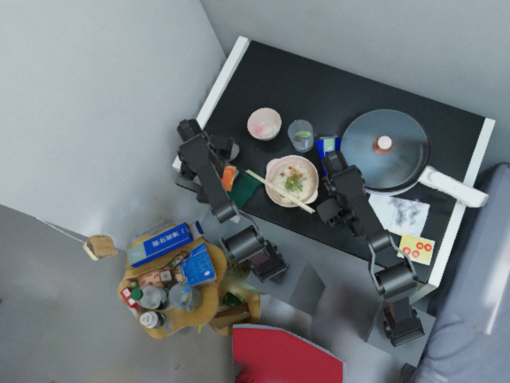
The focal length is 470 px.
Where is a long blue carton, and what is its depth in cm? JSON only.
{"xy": [187, 235], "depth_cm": 155.2}
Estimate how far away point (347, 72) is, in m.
1.519
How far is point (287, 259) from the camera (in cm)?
137.1
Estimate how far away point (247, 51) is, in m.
1.603
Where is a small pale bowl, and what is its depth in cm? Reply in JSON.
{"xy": [258, 121], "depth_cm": 150.1}
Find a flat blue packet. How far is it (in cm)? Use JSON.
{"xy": [199, 260], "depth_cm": 154.6}
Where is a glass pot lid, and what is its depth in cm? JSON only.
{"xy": [384, 155], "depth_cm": 127.6}
